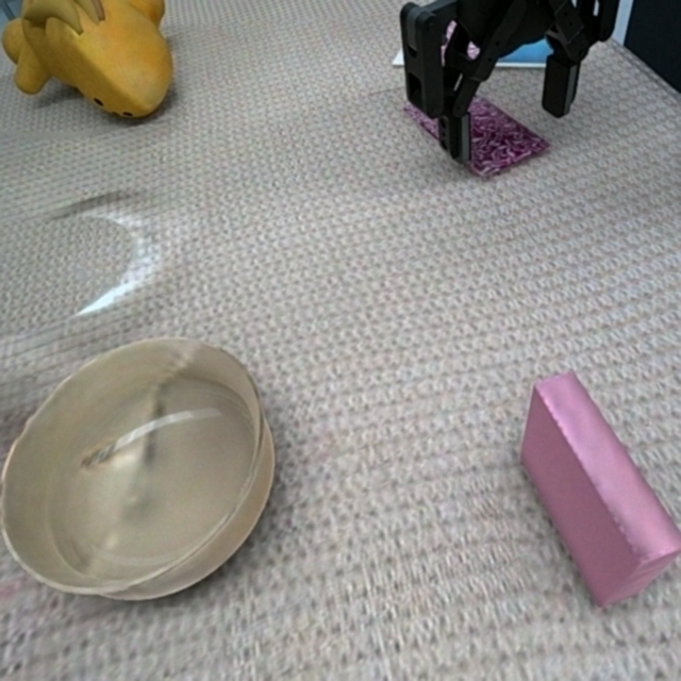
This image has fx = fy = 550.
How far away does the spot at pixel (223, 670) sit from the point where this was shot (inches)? I'd estimate 9.1 in.
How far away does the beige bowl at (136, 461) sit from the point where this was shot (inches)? I'd estimate 11.4 in.
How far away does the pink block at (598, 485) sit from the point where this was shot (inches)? I'd estimate 7.2 in.
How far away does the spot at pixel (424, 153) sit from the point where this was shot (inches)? I'd estimate 16.4 in.
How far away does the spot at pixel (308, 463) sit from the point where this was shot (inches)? I'd estimate 11.0 in.
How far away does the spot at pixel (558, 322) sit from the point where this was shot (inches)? I'd estimate 12.0 in.
